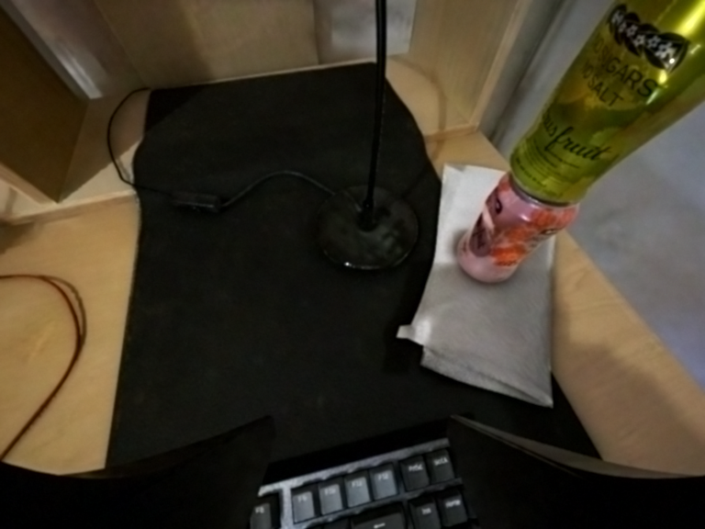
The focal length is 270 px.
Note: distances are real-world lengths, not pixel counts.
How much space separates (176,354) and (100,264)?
0.162 m

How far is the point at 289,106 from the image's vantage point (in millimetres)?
441

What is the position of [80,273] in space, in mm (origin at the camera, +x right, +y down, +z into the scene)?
(-314, 10, 313)

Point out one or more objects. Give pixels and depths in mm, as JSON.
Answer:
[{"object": "inline switch", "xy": [204, 200], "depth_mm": 335}, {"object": "orange cable", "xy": [2, 456], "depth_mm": 226}, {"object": "pink soda can", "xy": [509, 214], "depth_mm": 222}, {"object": "black gooseneck desk lamp", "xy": [375, 219], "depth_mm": 325}, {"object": "white folded paper", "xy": [457, 344], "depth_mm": 262}]

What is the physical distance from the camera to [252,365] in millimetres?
262

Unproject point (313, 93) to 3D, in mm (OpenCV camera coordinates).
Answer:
(-66, -291, 462)

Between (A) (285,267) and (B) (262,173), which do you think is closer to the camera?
(A) (285,267)

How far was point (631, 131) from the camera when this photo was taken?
138 millimetres

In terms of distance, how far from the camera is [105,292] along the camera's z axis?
0.990 feet

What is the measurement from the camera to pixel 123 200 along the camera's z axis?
1.186ft

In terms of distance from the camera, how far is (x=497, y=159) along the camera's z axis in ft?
1.364

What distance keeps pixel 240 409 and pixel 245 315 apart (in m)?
0.088

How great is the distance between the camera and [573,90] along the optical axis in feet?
0.502

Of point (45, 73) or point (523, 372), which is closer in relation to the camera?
point (523, 372)

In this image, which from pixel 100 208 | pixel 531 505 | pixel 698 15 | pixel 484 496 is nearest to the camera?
pixel 531 505

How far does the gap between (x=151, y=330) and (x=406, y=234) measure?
0.953 feet

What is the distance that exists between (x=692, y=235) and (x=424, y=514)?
0.672 m

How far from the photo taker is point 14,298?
0.298m
